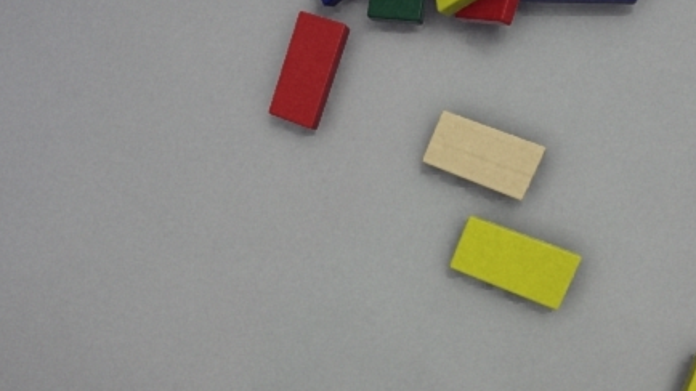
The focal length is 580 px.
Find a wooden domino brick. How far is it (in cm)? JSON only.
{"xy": [451, 143], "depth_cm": 21.7}
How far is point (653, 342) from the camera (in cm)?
20.8
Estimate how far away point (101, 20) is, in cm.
27.6
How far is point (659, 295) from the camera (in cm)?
20.5
